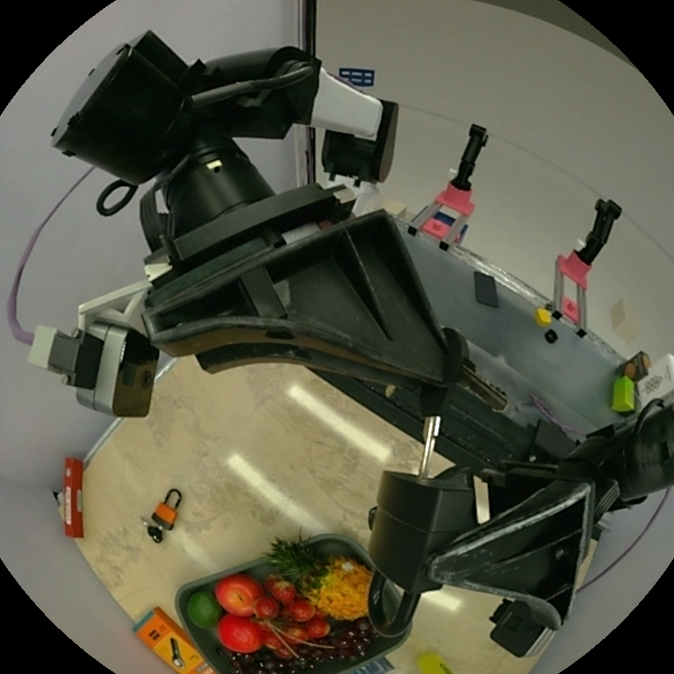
From where the camera sits, does the pineapple seen at (326, 591) lie nearer than the spot at pixel (430, 311)?
no
distance camera the red fruit seen at (238, 592)
Close to 10.7in.
the depth at the spot at pixel (215, 496)?
Its depth is about 16.4in.
Give the depth of the black padlock seen at (436, 505) relative to the camera.
I'd estimate 3.4in.
The spot at pixel (220, 259) — depth?
Somewhere near 3.3in.
What's the distance to the spot at pixel (212, 307) from the camera position?
3.6in, roughly.
what's the real distance the pineapple seen at (326, 591) to the spot at pixel (314, 547)
That's roughly 4.3in.
